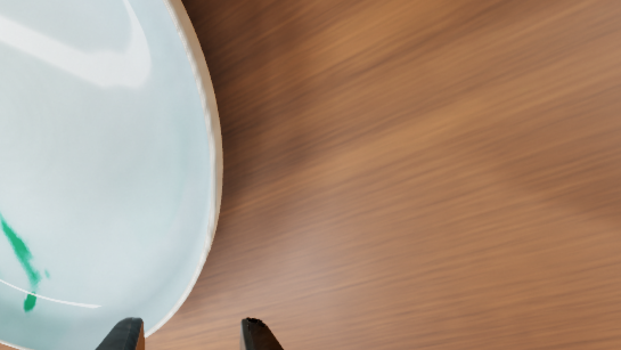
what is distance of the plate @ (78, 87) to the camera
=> 5.8 inches
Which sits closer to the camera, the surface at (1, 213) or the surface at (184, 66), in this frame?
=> the surface at (184, 66)
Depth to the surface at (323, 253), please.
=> 6.3 inches
